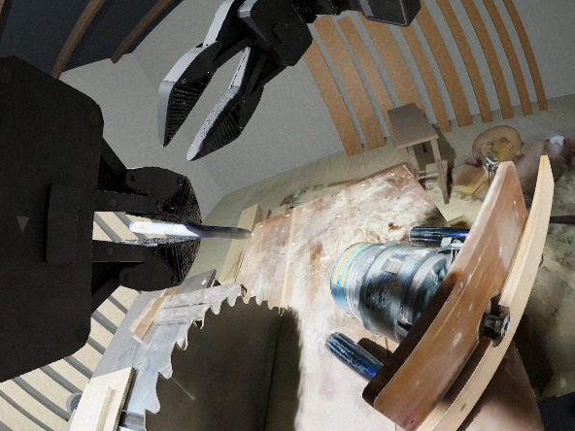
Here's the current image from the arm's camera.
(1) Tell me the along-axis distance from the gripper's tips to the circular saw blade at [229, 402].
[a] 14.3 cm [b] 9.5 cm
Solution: [b]
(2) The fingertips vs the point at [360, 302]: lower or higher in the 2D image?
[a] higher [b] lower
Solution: [a]
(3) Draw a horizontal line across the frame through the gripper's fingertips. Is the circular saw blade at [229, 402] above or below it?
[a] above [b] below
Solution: [b]
